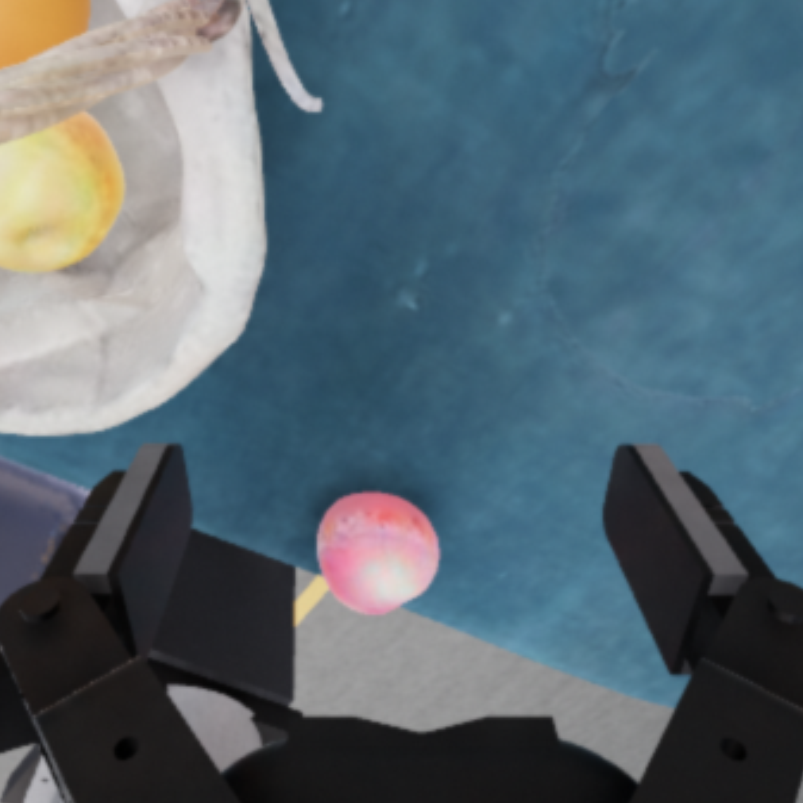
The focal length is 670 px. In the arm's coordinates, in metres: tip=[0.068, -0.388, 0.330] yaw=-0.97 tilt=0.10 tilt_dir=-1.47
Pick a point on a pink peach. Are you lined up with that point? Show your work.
Pink peach: at (353, 542)
Going straight down, the gripper lands at: (340, 180)
Offset right in the image ~ -0.001 m
Offset up in the image ~ -0.194 m
Image right, in the arm's axes = (cos(yaw), sin(yaw)) = (cos(-0.97), sin(-0.97)) = (0.565, -0.825)
Image up, in the arm's axes = (-sin(yaw), cos(yaw)) = (0.825, 0.565)
Move = offset right * image right + offset up * image up = -0.001 * (0.565, -0.825) + (-0.194) * (0.825, 0.565) = (-0.161, -0.109) m
Target = tip + move = (0.068, -0.388) + (-0.161, -0.109) = (-0.093, -0.497) m
Distance to move = sqrt((-0.161)**2 + (-0.109)**2) = 0.194 m
Lined up (within 0.02 m)? 0.194 >= 0.02, so no
